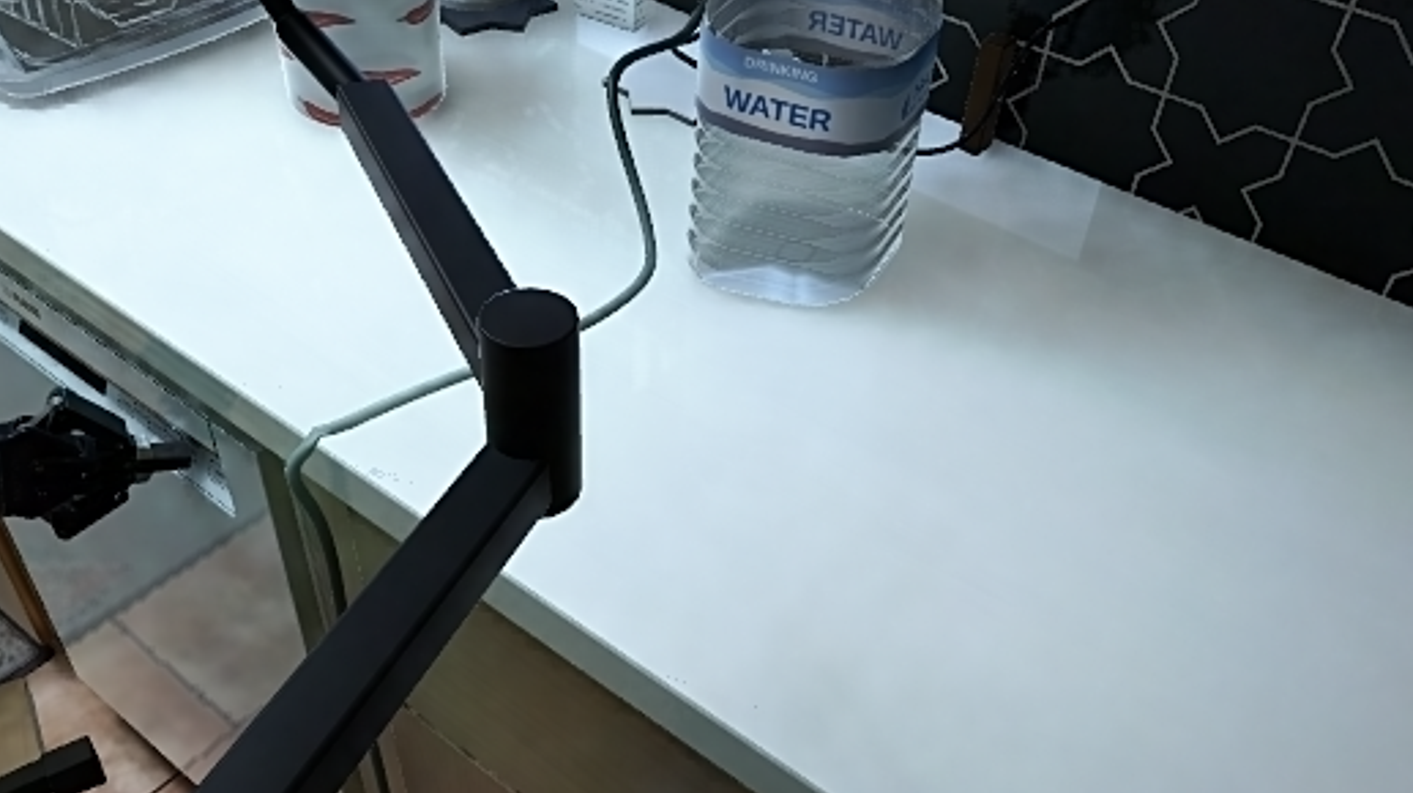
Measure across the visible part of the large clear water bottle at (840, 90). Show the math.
Real size ≈ 16.4 cm
Edges: (697, 67), (926, 105)
Size in pixels = √((926 - 697)² + (105 - 67)²) = 232 px
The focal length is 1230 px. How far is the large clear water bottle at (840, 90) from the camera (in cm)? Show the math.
Depth = focal length × real size / size in pixels = 1230 × 16.4 / 232 = 86.9 cm
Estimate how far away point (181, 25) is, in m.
1.130
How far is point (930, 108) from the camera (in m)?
1.137
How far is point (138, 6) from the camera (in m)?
1.115
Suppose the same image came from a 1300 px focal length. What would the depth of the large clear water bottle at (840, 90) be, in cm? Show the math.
Depth = focal length × real size / size in pixels = 1300 × 16.4 / 232 = 91.9 cm
